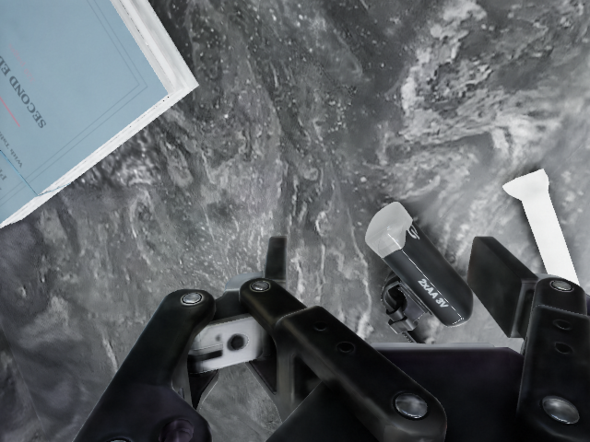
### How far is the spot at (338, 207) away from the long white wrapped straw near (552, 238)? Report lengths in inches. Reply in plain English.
The 3D distance between the spot at (338, 207) and the long white wrapped straw near (552, 238) comes to 5.1 inches.

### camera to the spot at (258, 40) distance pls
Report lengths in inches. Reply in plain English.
In camera coordinates, the spot at (258, 40) has a depth of 10.1 inches.

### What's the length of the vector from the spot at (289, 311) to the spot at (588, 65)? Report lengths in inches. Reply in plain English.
Going straight from the spot at (289, 311) to the spot at (588, 65) covers 8.5 inches.

